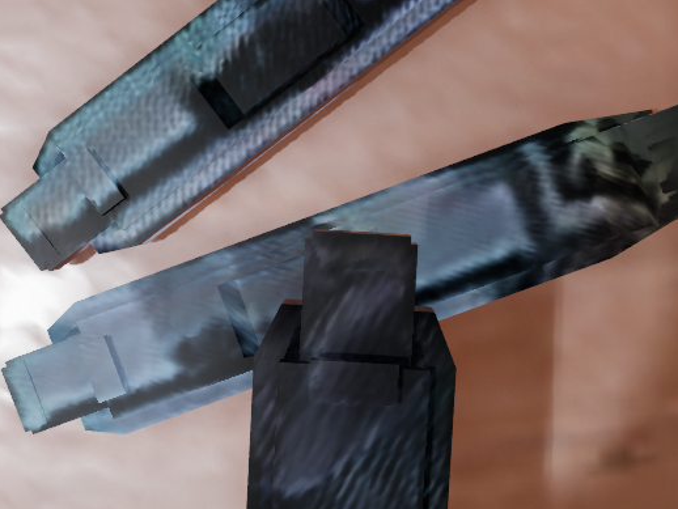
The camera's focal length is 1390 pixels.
[INFO] pixel x=579, y=247 camera distance: 15 centimetres
[INFO] depth at pixel x=77, y=170: 15 centimetres
[INFO] pixel x=300, y=410 z-depth: 10 centimetres
[INFO] range to pixel x=347, y=72: 15 centimetres
[INFO] pixel x=347, y=72 ↔ pixel x=670, y=151 distance: 3 centimetres
[INFO] camera depth of pixel x=453, y=194: 15 centimetres
[INFO] range to pixel x=670, y=151: 14 centimetres
[INFO] viewer distance to pixel x=496, y=236: 15 centimetres
